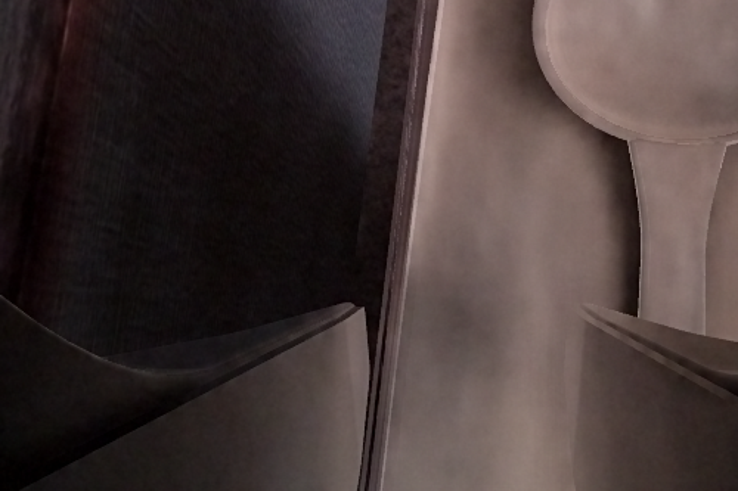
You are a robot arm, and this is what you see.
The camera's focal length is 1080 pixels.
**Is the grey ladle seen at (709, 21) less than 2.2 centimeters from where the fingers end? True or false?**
False

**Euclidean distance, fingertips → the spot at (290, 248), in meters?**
0.389 meters

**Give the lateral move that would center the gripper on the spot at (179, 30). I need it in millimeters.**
80 millimeters left

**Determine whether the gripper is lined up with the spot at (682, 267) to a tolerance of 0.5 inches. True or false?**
False

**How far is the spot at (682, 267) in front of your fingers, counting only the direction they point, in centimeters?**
1.3 centimeters

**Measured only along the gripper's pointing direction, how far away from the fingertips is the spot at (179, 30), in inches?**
6.5 inches

